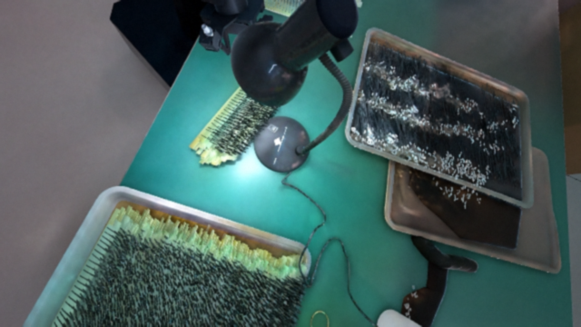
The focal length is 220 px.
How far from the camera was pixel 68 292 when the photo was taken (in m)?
0.382

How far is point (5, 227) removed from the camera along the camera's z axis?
949mm

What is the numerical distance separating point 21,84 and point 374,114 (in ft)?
5.435

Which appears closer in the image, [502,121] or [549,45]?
[502,121]

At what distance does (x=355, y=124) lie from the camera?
56.9 centimetres

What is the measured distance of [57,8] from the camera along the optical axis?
1185 mm

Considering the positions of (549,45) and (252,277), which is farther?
(549,45)

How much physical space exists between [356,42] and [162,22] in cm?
96.2

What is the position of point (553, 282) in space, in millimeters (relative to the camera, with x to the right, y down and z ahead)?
(766, 345, 631)

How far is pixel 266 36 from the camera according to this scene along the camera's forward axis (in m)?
0.258

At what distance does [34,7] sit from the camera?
3.803 feet

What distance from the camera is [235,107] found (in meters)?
0.506

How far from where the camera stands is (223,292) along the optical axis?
1.300ft

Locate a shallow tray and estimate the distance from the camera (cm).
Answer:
[528,248], 63.3 cm

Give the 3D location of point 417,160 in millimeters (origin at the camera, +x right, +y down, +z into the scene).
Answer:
(335, -8, 572)

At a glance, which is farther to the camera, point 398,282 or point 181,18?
point 181,18

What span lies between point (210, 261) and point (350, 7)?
452 millimetres

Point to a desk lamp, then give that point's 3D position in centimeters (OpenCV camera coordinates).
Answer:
(259, 56), at (-3.8, -12.8, 26.0)

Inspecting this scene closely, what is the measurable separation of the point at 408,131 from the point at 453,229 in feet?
0.951
